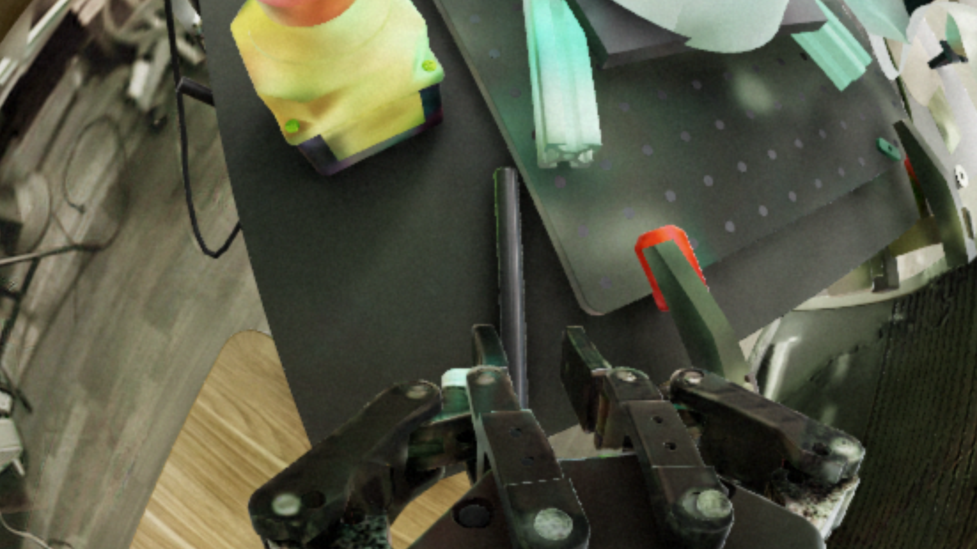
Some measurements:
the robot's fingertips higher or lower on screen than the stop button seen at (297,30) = lower
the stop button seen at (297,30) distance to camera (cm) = 17.2
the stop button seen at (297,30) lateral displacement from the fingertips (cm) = left 9.0
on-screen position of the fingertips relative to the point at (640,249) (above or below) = below
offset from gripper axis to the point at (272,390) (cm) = left 22.0, then down 17.3
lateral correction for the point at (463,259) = left
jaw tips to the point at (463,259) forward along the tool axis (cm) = 6.7
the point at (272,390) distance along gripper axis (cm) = 27.6
